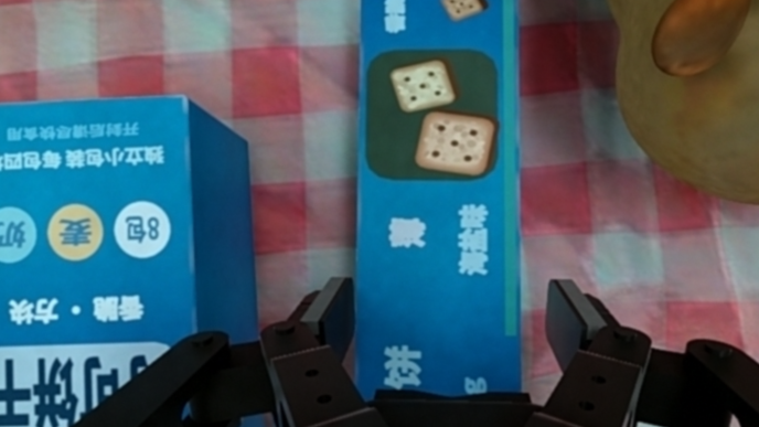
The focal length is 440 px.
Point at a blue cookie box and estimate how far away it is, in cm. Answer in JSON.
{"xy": [466, 67], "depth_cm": 14.4}
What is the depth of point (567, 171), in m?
0.186
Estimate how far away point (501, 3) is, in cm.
14.4
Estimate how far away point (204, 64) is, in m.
0.198
